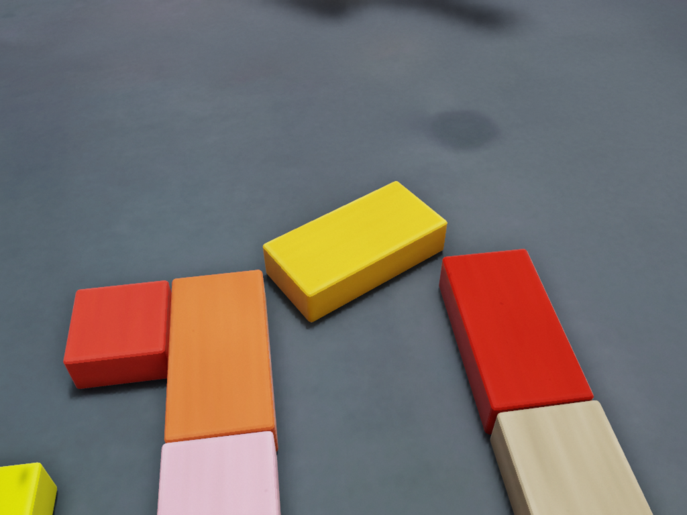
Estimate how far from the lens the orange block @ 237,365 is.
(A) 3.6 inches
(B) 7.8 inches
B
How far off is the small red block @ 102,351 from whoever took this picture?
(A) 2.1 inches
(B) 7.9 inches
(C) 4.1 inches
B
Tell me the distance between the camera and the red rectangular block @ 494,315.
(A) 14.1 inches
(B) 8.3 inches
B
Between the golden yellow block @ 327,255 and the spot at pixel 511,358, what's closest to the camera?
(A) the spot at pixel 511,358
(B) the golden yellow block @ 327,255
A
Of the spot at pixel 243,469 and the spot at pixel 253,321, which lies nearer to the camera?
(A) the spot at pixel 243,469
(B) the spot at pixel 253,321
A
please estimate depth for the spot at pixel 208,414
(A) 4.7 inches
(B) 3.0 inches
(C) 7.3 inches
C
